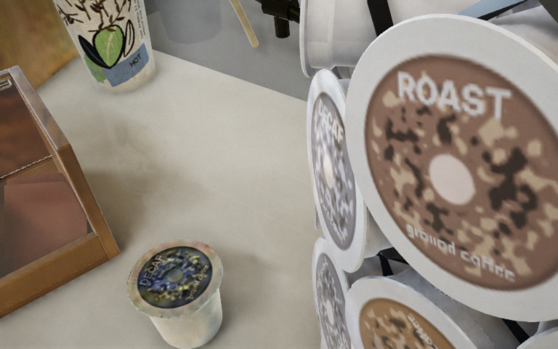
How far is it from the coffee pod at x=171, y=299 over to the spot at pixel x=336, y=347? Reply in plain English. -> The distance from the coffee pod at x=171, y=299 to the spot at pixel x=336, y=347 is 0.120 metres.
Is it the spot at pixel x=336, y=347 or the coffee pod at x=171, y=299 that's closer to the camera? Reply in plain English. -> Out of the spot at pixel x=336, y=347 and the coffee pod at x=171, y=299, closest to the camera is the spot at pixel x=336, y=347.
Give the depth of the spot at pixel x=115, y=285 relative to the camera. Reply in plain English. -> The distance between the lens and the spot at pixel x=115, y=285 is 0.337 metres.
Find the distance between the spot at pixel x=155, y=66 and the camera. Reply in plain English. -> From the look of it, the spot at pixel x=155, y=66 is 0.530 metres from the camera.
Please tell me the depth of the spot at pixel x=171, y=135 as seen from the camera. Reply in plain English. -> In camera coordinates, the spot at pixel x=171, y=135 has a depth of 0.446 metres.
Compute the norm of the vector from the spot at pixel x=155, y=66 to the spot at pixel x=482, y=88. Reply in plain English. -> As the crow flies, the spot at pixel x=155, y=66 to the spot at pixel x=482, y=88 is 0.491 metres.
